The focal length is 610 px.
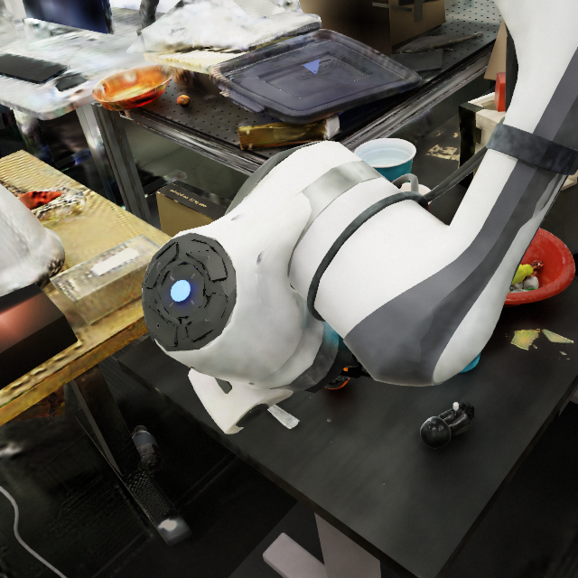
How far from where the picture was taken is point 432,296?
0.33 metres

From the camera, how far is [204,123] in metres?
1.23

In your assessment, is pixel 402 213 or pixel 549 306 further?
pixel 549 306

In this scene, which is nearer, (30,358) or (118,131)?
(30,358)

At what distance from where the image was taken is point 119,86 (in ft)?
4.65

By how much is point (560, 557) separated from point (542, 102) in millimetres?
1260

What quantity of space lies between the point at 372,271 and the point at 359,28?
3.817 feet

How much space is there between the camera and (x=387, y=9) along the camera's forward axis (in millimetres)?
1278

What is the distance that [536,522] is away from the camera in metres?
1.34

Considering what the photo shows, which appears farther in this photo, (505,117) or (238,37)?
(238,37)

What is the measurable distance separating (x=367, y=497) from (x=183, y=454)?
3.502 feet

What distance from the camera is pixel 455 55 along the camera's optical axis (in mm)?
1280

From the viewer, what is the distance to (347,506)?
2.027ft

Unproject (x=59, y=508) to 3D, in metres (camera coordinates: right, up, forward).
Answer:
(-0.574, -0.547, 1.523)

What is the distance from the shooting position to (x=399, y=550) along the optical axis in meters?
0.57

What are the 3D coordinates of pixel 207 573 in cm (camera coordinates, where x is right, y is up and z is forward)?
(-18.0, -62.7, 134.5)

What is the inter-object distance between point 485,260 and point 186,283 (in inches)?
6.46
